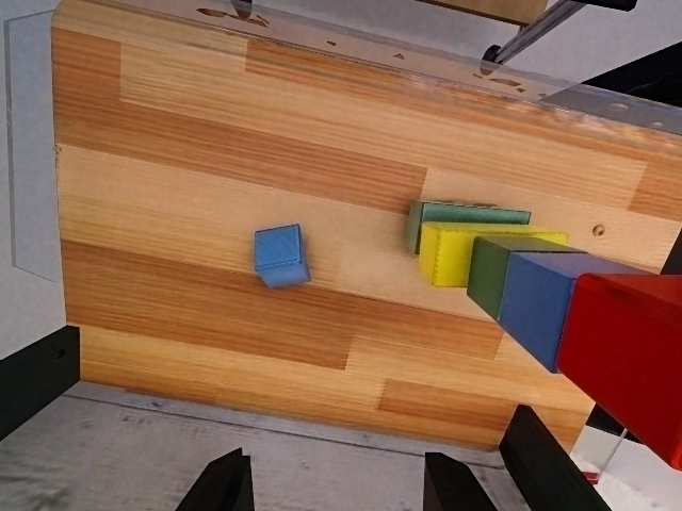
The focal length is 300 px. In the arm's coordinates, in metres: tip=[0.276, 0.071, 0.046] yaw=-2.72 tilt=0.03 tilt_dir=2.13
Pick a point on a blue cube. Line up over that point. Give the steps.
Blue cube: at (525, 296)
Spot straight below the gripper: (338, 312)
Offset right in the picture ≈ 0.060 m
Offset up in the picture ≈ 0.053 m
Picture right, in the arm's axes = (cos(yaw), sin(yaw)) = (cos(-2.72), sin(-2.72)) = (-0.912, -0.409)
Picture up, in the arm's axes = (-sin(yaw), cos(yaw)) = (0.409, -0.912)
Move = offset right × picture right + offset up × picture up = 0.060 × (-0.912, -0.409) + 0.053 × (0.409, -0.912) = (-0.033, -0.073) m
Target = tip + move = (0.276, 0.071) + (-0.033, -0.073) = (0.243, -0.002) m
Length of the move = √((-0.033)² + (-0.073)²) = 0.080 m
Lined up already (within 0.02 m)? 0.080 ≥ 0.02, so no
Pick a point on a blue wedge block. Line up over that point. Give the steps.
Blue wedge block: at (277, 265)
Spot straight below the gripper: (338, 312)
Offset right in the picture ≈ -0.037 m
Offset up in the picture ≈ 0.040 m
Picture right, in the arm's axes = (cos(yaw), sin(yaw)) = (cos(-2.72), sin(-2.72)) = (-0.912, -0.409)
Picture up, in the arm's axes = (-sin(yaw), cos(yaw)) = (0.409, -0.912)
Move = offset right × picture right + offset up × picture up = -0.037 × (-0.912, -0.409) + 0.040 × (0.409, -0.912) = (0.050, -0.021) m
Target = tip + move = (0.276, 0.071) + (0.050, -0.021) = (0.326, 0.050) m
Length of the move = √(0.050² + (-0.021)²) = 0.054 m
Lined up already (within 0.02 m)? 0.054 ≥ 0.02, so no
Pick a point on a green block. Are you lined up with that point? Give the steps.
Green block: at (482, 262)
Spot straight below the gripper: (338, 312)
Offset right in the picture ≈ 0.061 m
Offset up in the picture ≈ 0.056 m
Picture right, in the arm's axes = (cos(yaw), sin(yaw)) = (cos(-2.72), sin(-2.72)) = (-0.912, -0.409)
Picture up, in the arm's axes = (-sin(yaw), cos(yaw)) = (0.409, -0.912)
Move = offset right × picture right + offset up × picture up = 0.061 × (-0.912, -0.409) + 0.056 × (0.409, -0.912) = (-0.033, -0.076) m
Target = tip + move = (0.276, 0.071) + (-0.033, -0.076) = (0.243, -0.005) m
Length of the move = √((-0.033)² + (-0.076)²) = 0.083 m
Lined up (within 0.02 m)? 0.083 ≥ 0.02, so no
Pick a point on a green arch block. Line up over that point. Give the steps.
Green arch block: at (445, 212)
Spot straight below the gripper: (338, 312)
Offset right in the picture ≈ 0.058 m
Offset up in the picture ≈ 0.073 m
Picture right, in the arm's axes = (cos(yaw), sin(yaw)) = (cos(-2.72), sin(-2.72)) = (-0.912, -0.409)
Picture up, in the arm's axes = (-sin(yaw), cos(yaw)) = (0.409, -0.912)
Move = offset right × picture right + offset up × picture up = 0.058 × (-0.912, -0.409) + 0.073 × (0.409, -0.912) = (-0.023, -0.090) m
Target = tip + move = (0.276, 0.071) + (-0.023, -0.090) = (0.253, -0.019) m
Length of the move = √((-0.023)² + (-0.090)²) = 0.093 m
Lined up already (within 0.02 m)? 0.093 ≥ 0.02, so no
